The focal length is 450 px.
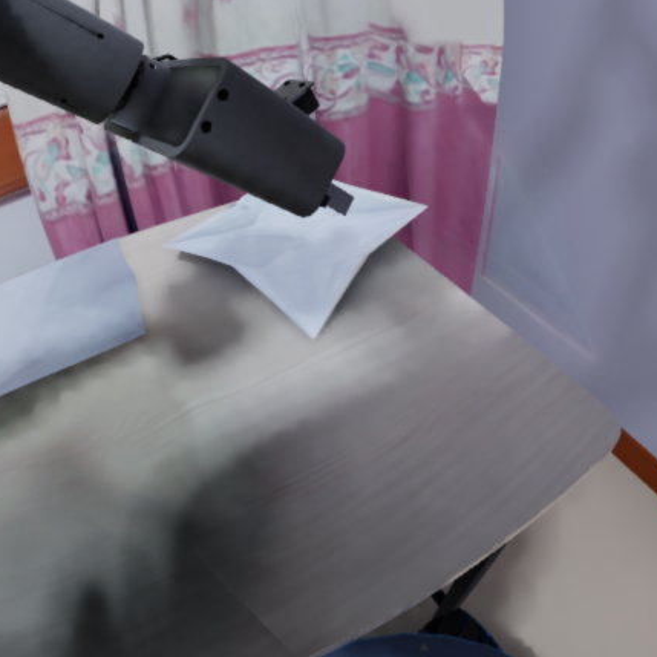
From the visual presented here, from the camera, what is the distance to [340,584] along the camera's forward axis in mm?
215

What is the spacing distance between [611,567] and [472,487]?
88.9 cm

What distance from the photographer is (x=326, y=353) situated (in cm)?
34.6

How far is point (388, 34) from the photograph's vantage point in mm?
722

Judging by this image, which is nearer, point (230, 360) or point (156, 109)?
point (156, 109)

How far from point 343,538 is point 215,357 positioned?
17.8 cm

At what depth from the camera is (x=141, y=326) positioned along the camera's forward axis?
0.38 m

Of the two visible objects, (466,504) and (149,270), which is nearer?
(466,504)

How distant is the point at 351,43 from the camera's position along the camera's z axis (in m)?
0.66

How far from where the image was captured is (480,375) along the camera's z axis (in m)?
0.32

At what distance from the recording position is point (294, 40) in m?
0.58

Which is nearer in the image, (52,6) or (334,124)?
(52,6)

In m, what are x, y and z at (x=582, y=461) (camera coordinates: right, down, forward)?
(0.163, 0.092, 0.250)

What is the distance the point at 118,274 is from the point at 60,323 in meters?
0.09

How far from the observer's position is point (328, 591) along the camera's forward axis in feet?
0.70

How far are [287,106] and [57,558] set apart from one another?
11.56 inches

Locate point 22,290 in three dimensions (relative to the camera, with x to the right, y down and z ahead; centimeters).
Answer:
(-36.3, -3.6, 44.0)

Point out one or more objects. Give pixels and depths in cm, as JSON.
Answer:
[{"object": "white creased paper sheet", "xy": [2, 346], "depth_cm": 37.0}]
